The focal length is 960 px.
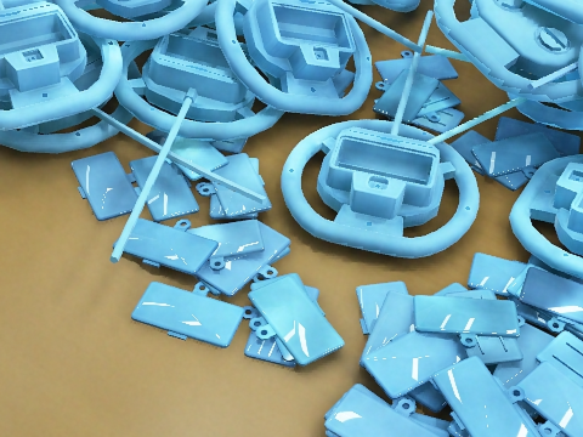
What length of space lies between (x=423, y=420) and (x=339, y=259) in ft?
0.334

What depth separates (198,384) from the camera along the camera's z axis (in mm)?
426

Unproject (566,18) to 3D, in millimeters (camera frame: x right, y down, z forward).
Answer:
(146, -106, 507)

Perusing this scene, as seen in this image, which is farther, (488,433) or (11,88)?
(11,88)

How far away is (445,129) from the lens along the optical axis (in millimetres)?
561

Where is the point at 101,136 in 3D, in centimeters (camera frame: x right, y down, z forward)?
(-10.5, -4.5, 53.1)

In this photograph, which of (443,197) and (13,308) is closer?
(13,308)

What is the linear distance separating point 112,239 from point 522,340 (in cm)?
20.7

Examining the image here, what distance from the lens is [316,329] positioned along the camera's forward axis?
444mm

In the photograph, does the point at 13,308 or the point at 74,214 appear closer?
the point at 13,308

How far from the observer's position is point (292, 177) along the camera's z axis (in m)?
0.505

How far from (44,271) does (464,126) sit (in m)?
0.240

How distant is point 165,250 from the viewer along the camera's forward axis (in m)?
0.474

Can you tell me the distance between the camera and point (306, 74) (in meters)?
0.547

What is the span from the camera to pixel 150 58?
0.559 metres

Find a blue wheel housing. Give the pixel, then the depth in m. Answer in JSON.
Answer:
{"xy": [386, 182], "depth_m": 0.489}

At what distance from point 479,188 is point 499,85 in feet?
0.207

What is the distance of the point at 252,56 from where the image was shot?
548mm

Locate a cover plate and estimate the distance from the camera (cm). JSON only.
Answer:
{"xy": [555, 397], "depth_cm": 41.7}
